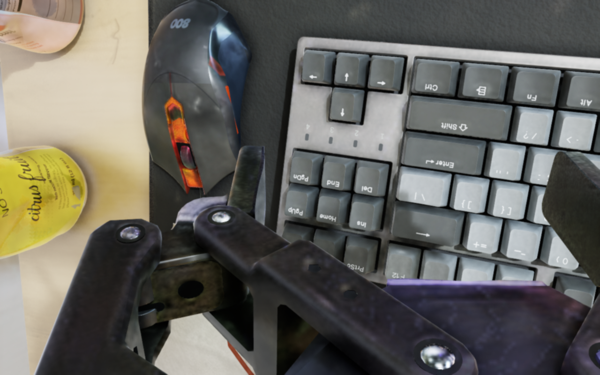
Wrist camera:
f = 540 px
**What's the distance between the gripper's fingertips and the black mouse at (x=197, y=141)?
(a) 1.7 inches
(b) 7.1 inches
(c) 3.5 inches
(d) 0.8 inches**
b

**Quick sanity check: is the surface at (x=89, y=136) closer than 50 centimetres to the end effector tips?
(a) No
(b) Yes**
b

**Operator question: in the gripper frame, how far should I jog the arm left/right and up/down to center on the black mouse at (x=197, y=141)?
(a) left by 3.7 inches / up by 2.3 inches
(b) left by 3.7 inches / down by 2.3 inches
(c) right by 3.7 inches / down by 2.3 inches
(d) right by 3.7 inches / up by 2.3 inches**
b

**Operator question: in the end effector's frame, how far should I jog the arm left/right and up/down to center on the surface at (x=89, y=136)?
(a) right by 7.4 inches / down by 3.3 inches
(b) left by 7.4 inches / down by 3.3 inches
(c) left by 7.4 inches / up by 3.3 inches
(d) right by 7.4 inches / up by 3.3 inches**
b

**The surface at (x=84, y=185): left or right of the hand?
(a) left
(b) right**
a

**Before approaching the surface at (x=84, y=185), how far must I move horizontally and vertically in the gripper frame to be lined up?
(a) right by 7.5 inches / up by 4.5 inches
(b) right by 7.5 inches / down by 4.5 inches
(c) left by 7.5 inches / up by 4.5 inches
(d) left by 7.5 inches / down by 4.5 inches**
d

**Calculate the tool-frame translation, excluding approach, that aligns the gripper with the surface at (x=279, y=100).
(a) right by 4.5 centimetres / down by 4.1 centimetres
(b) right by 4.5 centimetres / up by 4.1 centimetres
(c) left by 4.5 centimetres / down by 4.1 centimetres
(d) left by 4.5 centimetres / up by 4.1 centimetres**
c

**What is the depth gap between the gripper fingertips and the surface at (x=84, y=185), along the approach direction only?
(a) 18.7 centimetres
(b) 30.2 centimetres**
a

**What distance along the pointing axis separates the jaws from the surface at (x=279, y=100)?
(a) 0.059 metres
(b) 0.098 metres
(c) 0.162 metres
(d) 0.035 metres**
c

